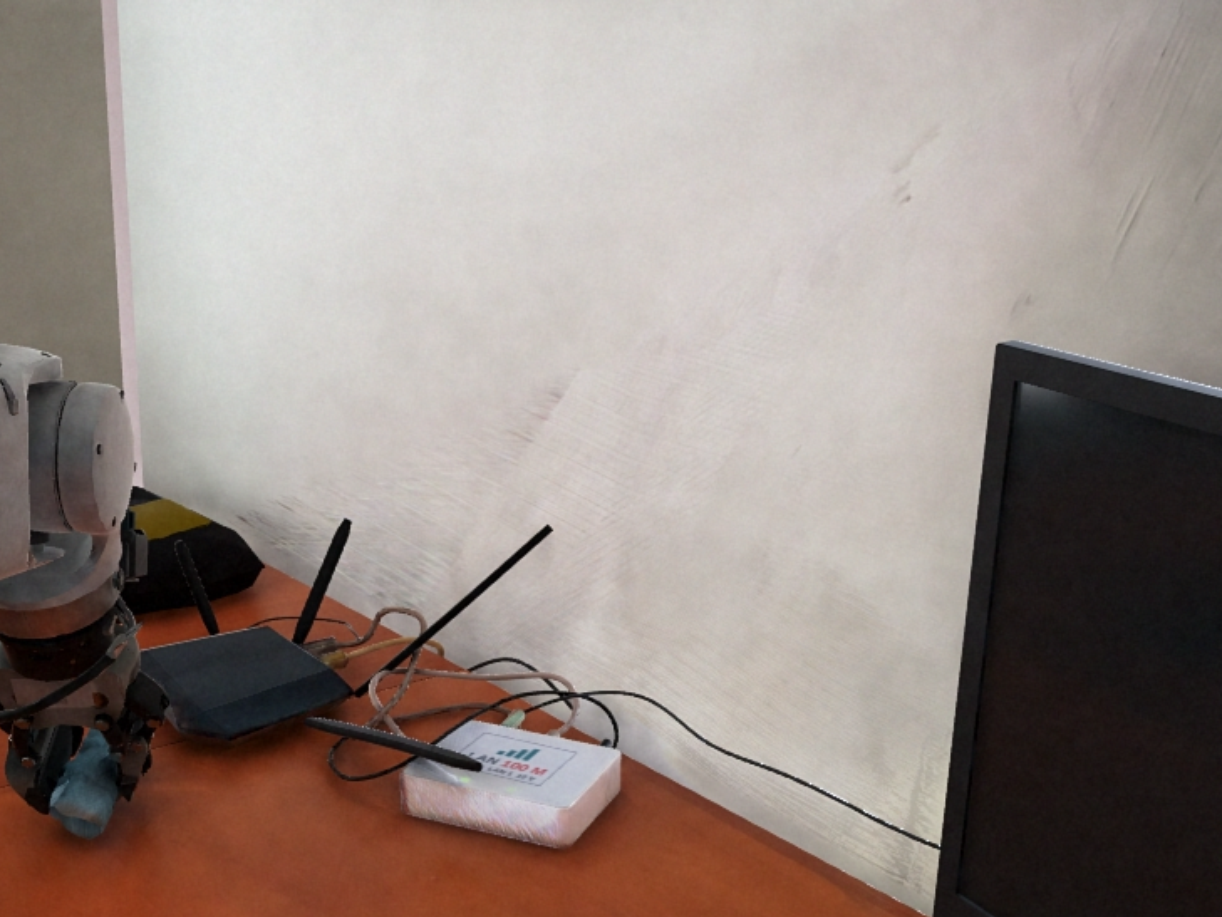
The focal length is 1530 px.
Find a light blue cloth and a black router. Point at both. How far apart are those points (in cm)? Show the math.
Light blue cloth: pixel (82, 815), depth ≈ 87.1 cm
Black router: pixel (253, 666), depth ≈ 109.6 cm
Gap across the image ≈ 7.2 cm
Depth gap = 109.6 - 87.1 = 22.5 cm
Distance = sqrt(gap across the image^2 + depth gap^2) = sqrt(7.2^2 + 22.5^2) = 23.6 cm
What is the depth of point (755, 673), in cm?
96.6
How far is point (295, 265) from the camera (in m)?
1.322
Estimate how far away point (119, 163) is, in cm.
173.0
